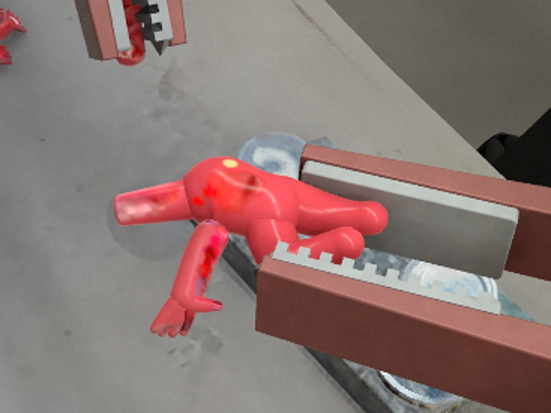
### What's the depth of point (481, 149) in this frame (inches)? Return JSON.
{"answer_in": 49.0}

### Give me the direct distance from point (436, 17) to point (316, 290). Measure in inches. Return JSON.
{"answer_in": 56.2}

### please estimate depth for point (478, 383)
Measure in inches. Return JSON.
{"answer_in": 8.7}

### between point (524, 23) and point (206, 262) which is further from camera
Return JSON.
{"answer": "point (524, 23)"}

